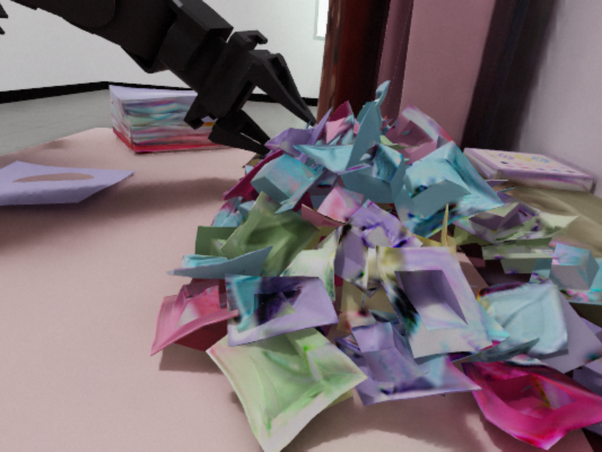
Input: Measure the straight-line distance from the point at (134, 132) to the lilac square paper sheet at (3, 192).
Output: 19.0 cm
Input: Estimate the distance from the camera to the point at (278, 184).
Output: 23.4 cm
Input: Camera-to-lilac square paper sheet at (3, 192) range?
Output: 38.0 cm
